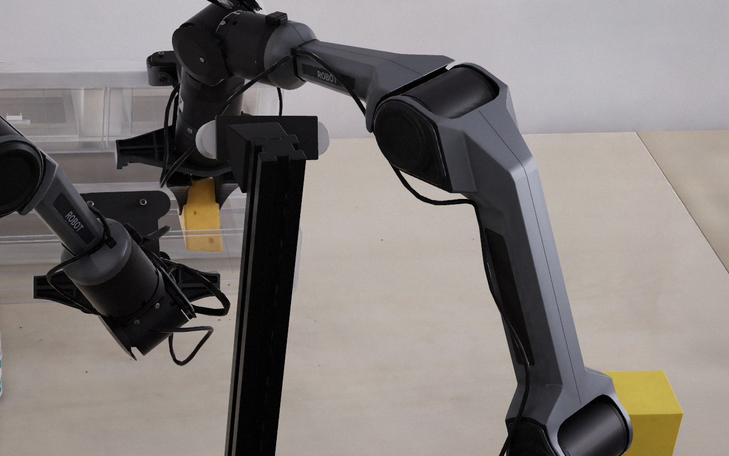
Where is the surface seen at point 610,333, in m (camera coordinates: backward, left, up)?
(-1.917, -0.252, -0.108)

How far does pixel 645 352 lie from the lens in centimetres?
189.6

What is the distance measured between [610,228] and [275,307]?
868 mm

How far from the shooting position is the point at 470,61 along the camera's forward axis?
215.9 centimetres

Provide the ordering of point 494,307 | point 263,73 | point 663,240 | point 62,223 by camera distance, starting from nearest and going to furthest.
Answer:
point 62,223
point 263,73
point 494,307
point 663,240

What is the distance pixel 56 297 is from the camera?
164.0 centimetres

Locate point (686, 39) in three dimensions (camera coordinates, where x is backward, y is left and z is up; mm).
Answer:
(-2206, -379, 222)

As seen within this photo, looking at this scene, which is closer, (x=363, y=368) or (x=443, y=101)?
(x=443, y=101)

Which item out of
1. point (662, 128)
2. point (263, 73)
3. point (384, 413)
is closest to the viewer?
point (263, 73)

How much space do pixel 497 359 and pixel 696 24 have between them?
0.563m

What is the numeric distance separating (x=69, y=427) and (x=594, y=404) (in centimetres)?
49.8

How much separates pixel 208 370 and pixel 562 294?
45.8 centimetres

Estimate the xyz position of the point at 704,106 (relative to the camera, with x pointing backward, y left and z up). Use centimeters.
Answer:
(-226.7, -41.2, 14.7)

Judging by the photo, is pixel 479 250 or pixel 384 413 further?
pixel 479 250

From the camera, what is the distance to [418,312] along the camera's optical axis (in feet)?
6.271

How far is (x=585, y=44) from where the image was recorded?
2180mm

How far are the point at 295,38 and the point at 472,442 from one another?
0.441 m

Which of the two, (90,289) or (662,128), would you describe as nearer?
(90,289)

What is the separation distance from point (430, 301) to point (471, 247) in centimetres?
11.6

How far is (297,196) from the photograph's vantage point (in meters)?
1.231

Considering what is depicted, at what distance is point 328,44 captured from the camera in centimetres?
153.7

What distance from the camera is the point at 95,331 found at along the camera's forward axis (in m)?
1.828

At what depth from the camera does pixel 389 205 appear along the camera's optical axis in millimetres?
2071
